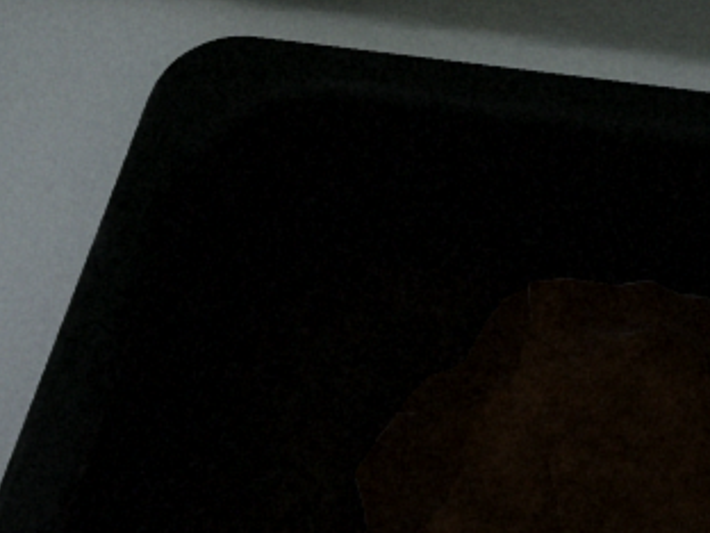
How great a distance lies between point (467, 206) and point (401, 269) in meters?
0.024

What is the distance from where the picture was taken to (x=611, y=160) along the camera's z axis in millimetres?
180

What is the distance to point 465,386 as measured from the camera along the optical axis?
0.202 m

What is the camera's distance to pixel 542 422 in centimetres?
18.9

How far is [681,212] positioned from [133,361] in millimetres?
82

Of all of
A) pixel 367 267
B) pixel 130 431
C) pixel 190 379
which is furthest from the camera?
pixel 367 267

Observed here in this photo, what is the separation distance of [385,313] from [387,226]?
1.5cm

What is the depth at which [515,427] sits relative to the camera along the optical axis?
0.190m

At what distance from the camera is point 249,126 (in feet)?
0.604

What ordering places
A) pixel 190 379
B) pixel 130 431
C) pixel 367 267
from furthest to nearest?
1. pixel 367 267
2. pixel 190 379
3. pixel 130 431

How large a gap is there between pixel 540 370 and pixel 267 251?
4.9cm

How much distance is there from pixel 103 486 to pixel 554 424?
0.065 meters

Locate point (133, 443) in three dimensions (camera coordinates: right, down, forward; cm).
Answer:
(-3.0, 2.4, 17.6)

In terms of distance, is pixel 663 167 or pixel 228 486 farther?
pixel 228 486

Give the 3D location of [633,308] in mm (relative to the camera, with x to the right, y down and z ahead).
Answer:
(44, 7, 201)

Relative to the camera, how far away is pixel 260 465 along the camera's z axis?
0.204 m

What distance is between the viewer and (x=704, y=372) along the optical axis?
0.186m

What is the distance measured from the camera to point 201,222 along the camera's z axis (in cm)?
18.9

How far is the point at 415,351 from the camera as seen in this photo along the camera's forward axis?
211 mm

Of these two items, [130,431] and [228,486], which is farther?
[228,486]

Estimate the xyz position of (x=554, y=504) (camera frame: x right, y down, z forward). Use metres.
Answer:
(0.028, 0.033, 0.179)

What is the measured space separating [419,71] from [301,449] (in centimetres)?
6.4
